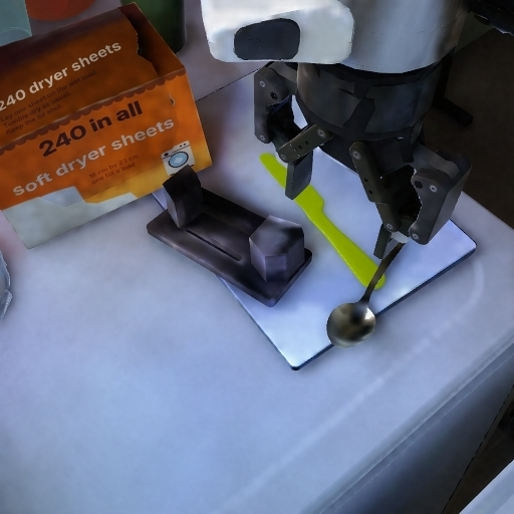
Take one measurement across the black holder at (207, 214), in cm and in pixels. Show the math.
Physical size ~ 13.3 cm
Edge pixels: (163, 192), (300, 275)
Size in pixels = sqrt((300 - 163)**2 + (275 - 192)**2) = 160 px
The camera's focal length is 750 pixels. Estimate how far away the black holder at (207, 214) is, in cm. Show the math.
Depth = focal length * physical size / size in pixels = 750 * 13.3 / 160 = 62.3 cm
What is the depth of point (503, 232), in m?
0.649
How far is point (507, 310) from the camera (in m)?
0.604
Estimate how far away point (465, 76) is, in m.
2.095
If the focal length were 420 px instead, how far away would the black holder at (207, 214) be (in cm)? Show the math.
Depth = focal length * physical size / size in pixels = 420 * 13.3 / 160 = 34.9 cm
